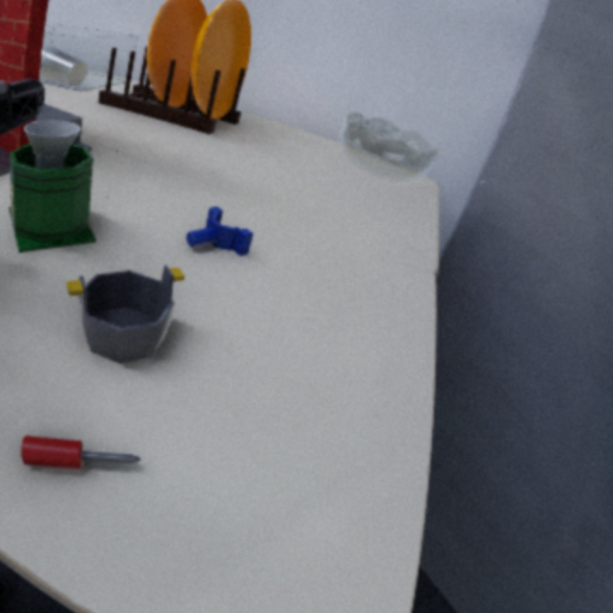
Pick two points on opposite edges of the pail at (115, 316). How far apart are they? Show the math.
Physical size ≈ 5.3 cm
Edge pixels: (80, 321), (174, 310)
Apparent size = sqrt((174 - 80)^2 + (321 - 310)^2) = 95 px
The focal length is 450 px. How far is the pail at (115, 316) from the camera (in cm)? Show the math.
Depth = focal length * physical size / apparent size = 450 * 5.3 / 95 = 25.1 cm
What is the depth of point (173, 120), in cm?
63.9
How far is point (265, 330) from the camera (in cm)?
29.7
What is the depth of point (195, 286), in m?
0.318
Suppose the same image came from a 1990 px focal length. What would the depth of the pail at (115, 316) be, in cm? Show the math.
Depth = focal length * physical size / apparent size = 1990 * 5.3 / 95 = 111.0 cm
